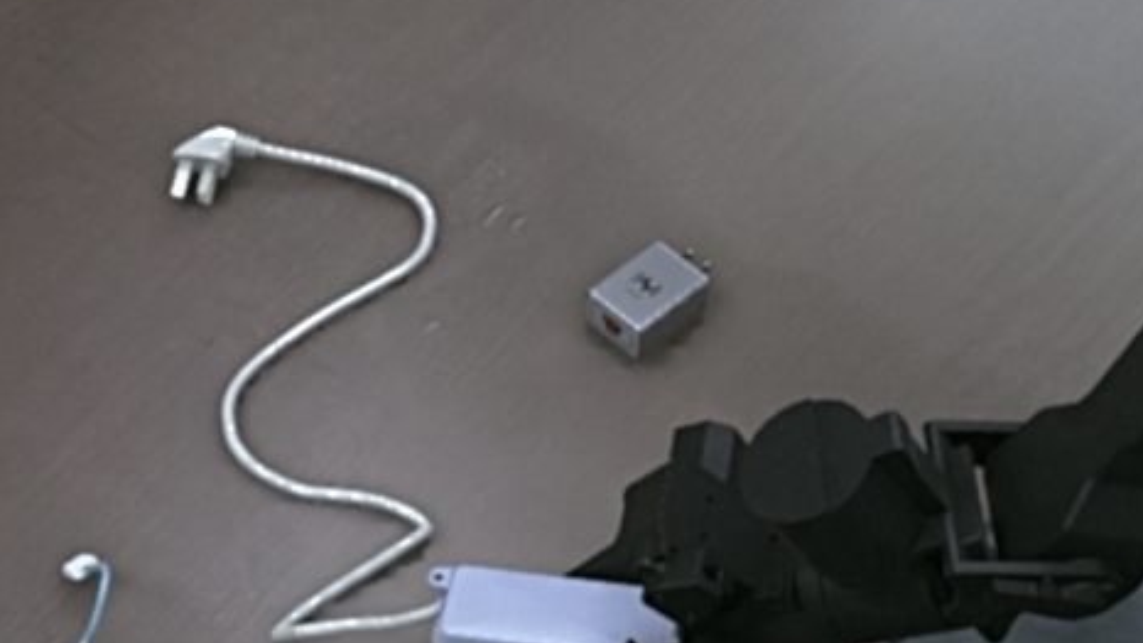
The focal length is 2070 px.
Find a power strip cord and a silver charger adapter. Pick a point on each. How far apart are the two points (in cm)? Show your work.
Power strip cord: pixel (388, 555), depth ≈ 106.1 cm
Silver charger adapter: pixel (646, 295), depth ≈ 111.3 cm
Difference in the image plane ≈ 19.9 cm
Depth difference = 111.3 - 106.1 = 5.2 cm
Straight-line distance = √(difference in the image plane² + depth difference²) = √(19.9² + 5.2²) = 20.6 cm
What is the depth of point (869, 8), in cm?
124.6
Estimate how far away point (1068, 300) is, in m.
1.119
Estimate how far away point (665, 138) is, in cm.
120.7
